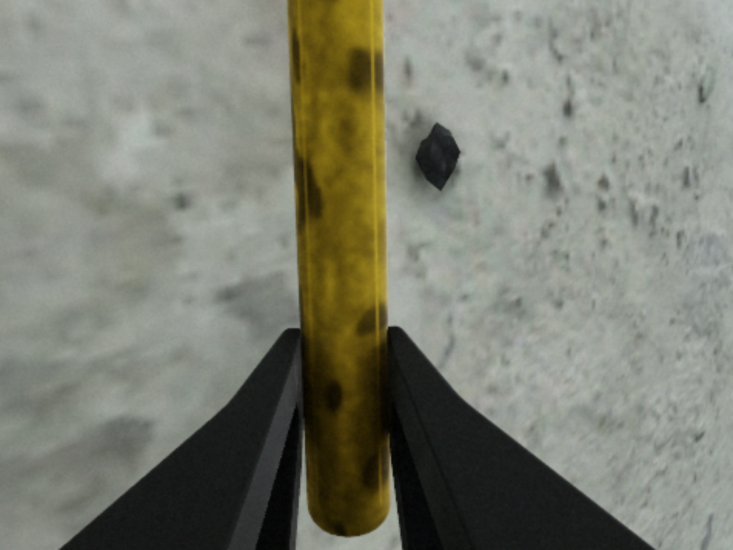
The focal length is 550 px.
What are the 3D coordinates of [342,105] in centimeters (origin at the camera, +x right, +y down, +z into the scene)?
(-0.4, -3.0, 9.5)

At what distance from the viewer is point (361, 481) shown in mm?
110

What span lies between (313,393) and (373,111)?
5.5 cm

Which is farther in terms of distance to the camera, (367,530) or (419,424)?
(367,530)

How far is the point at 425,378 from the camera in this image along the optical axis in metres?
0.088

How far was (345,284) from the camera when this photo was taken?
0.332ft

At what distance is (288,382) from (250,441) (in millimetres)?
21

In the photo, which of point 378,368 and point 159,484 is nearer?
point 159,484

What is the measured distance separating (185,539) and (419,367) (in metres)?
0.048

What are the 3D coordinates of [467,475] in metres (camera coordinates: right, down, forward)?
(0.011, 0.022, 0.063)

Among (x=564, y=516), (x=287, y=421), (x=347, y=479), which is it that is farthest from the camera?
(x=347, y=479)

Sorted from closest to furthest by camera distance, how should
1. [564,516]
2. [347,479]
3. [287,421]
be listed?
[564,516], [287,421], [347,479]

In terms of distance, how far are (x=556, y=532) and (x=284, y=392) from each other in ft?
0.144

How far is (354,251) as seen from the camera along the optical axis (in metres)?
0.100

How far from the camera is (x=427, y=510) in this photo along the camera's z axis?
0.318ft

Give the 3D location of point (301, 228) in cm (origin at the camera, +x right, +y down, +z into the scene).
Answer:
(-1.3, -0.9, 10.3)

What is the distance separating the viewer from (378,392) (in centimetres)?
10.9

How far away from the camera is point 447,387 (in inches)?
3.32

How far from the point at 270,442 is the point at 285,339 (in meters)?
0.032

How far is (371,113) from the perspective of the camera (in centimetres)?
9.7

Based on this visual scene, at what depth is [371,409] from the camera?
0.355ft

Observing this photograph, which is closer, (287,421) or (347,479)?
(287,421)

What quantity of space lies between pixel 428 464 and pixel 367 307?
0.038 m
